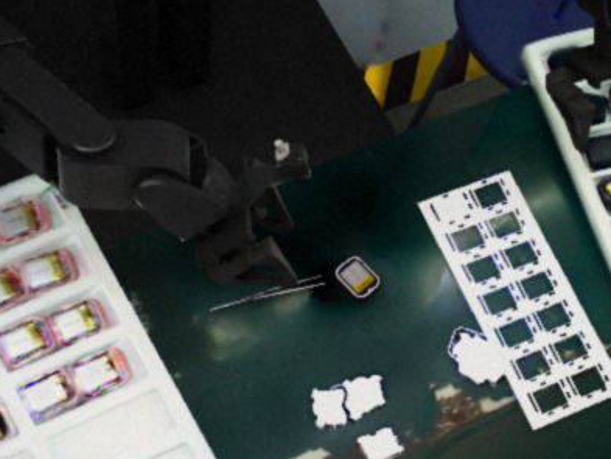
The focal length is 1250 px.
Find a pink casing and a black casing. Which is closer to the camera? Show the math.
Pink casing: at (11, 346), depth: about 118.2 cm
Black casing: at (356, 273), depth: about 133.2 cm
Comparison: 118.2 < 133.2
Answer: pink casing
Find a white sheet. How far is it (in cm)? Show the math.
Position in the image: (451, 210)
Opposite edges: (465, 186), (579, 409)
Apparent span = sqrt((579 - 465)^2 + (409 - 186)^2) = 250 px
True span: about 27.8 cm
Depth = focal length * true span / apparent span = 1250 * 27.8 / 250 = 139.0 cm
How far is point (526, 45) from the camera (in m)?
1.479
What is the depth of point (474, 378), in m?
1.311
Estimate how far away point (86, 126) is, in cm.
107.8
